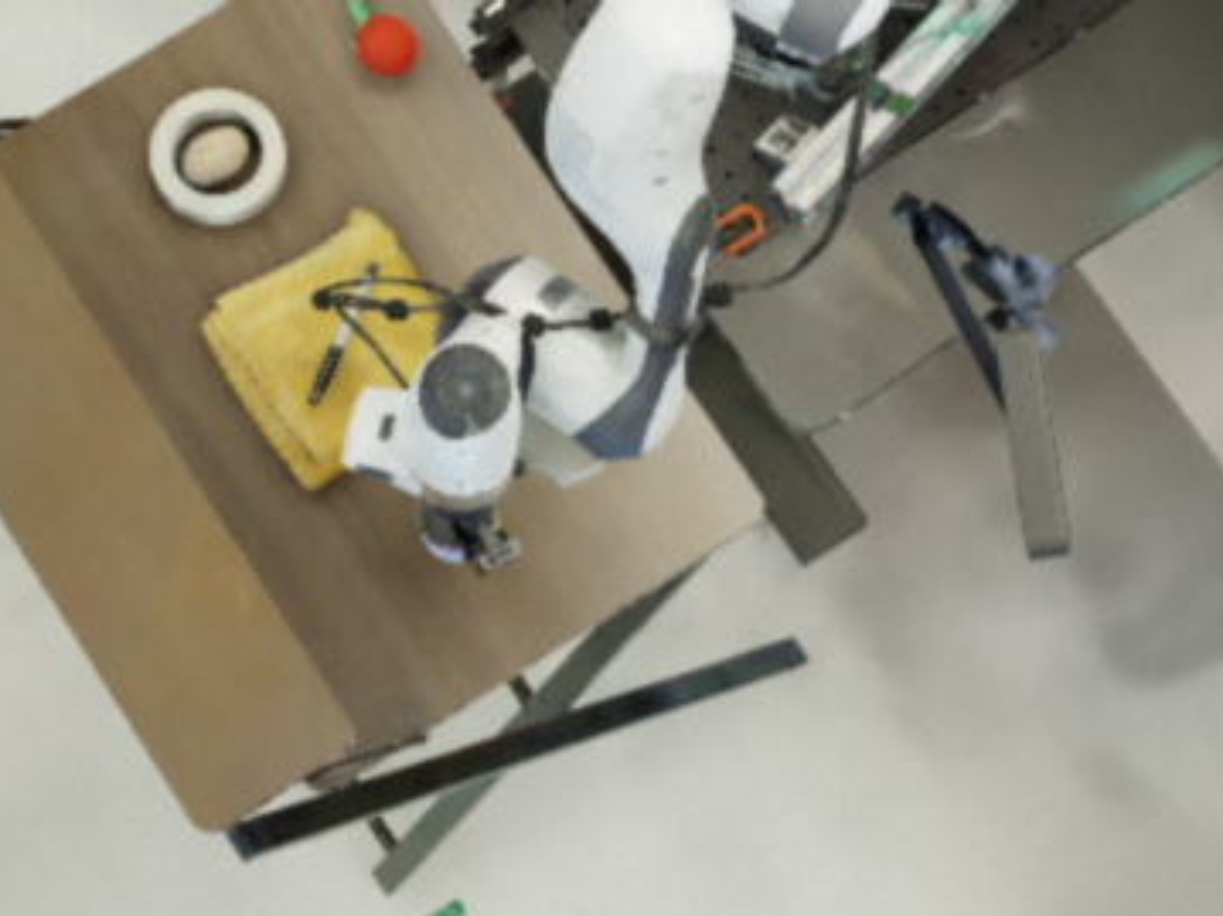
Give me the width of the white masking tape roll at (161, 161), please.
Answer: It measures about 0.11 m.
